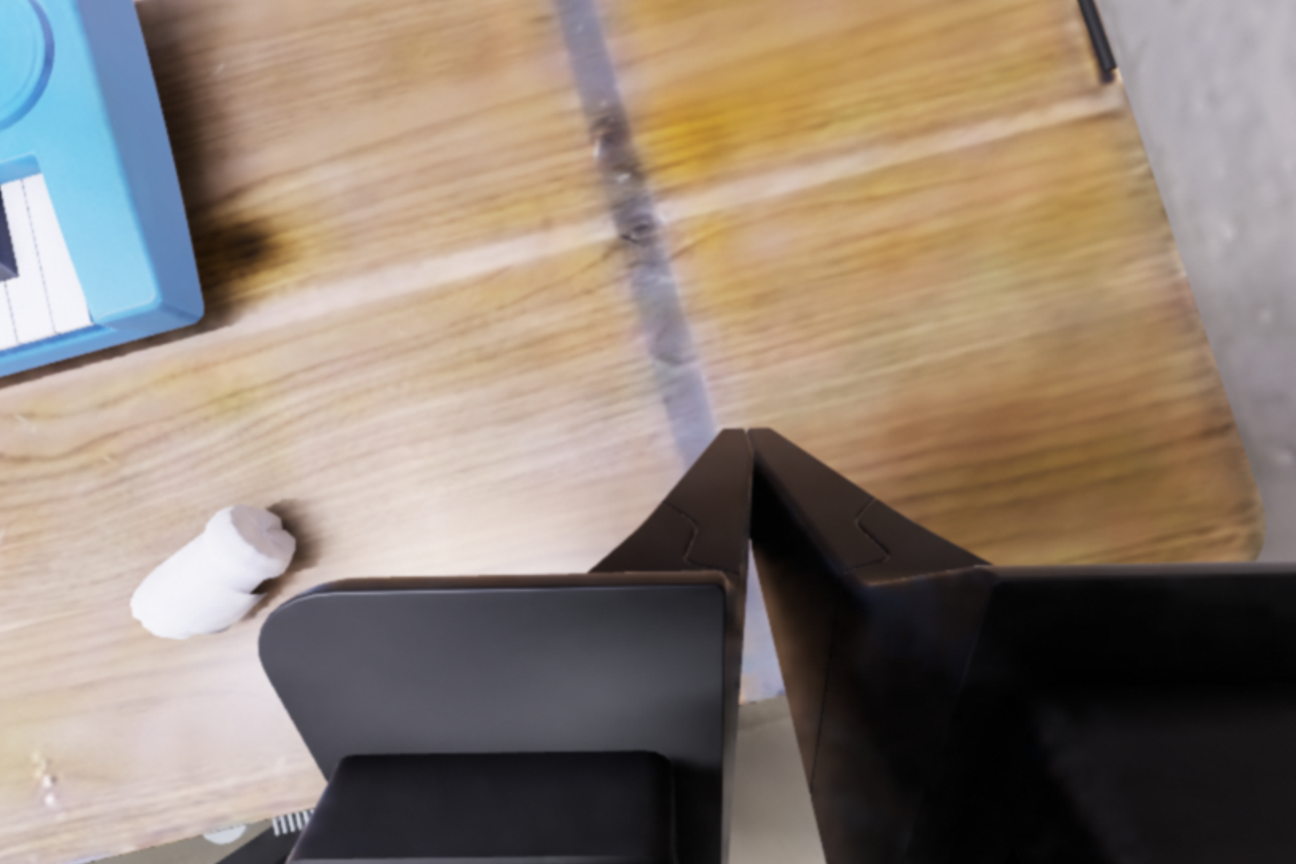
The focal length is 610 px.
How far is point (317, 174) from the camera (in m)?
0.286
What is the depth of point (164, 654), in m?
0.273
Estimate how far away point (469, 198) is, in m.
0.282
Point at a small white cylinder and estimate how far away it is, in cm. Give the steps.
Position in the image: (166, 601)
Endpoints: (186, 544), (247, 611)
Apparent span = √((247 − 186)² + (611 − 544)²) = 91 px
Physical span ≈ 3.6 cm
Distance from the camera = focal length × physical span ÷ apparent span = 610 × 3.6 ÷ 91 = 24.1 cm
